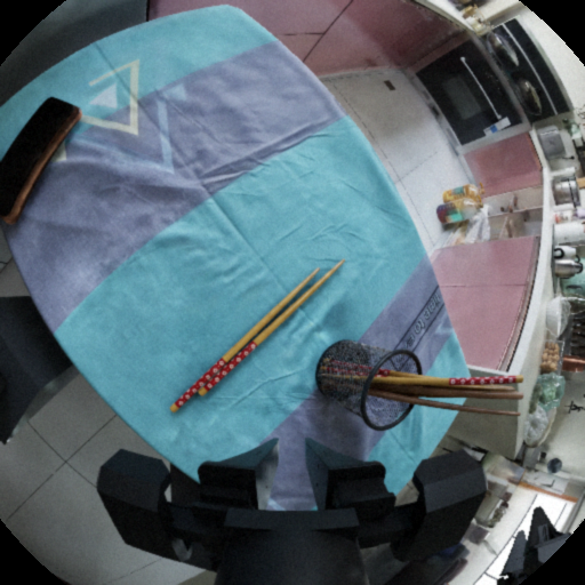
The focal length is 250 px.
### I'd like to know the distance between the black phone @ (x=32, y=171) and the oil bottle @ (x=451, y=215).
193.3 cm

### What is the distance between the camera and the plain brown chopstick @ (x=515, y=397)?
17.5 cm

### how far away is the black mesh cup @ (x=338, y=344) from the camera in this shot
32.2 cm

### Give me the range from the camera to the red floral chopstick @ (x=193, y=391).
24.3 cm

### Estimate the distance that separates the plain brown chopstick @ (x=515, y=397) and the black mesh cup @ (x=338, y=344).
22.9 cm

